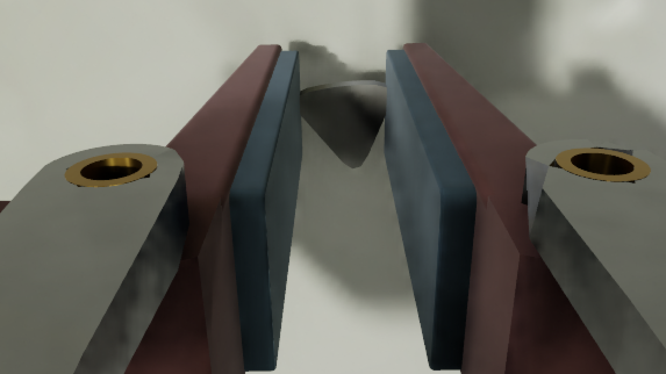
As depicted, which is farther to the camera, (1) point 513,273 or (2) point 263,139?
(2) point 263,139

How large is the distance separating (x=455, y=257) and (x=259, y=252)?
1.7 cm

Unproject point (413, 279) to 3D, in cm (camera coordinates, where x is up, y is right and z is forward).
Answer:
(-1.1, 0.9, 7.2)

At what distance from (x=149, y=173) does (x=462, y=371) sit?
3.6cm

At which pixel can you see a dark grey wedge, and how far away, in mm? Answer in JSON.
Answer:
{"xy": [342, 112], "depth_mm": 106}

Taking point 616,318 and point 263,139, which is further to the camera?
point 263,139

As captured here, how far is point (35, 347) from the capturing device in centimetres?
2.5

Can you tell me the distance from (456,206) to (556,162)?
12 mm

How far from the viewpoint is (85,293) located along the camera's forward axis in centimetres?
2.8

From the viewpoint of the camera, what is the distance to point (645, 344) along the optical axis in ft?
0.08

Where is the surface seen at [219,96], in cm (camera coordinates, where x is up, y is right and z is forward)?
(1.1, -1.4, 7.6)

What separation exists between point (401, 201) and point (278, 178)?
0.080 ft

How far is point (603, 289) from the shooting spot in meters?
0.03

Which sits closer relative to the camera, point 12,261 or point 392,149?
point 12,261

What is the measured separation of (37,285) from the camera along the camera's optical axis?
0.095ft

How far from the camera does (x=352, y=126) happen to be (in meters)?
0.11

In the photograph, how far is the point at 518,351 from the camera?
4.3 centimetres

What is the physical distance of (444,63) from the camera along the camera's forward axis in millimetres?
91
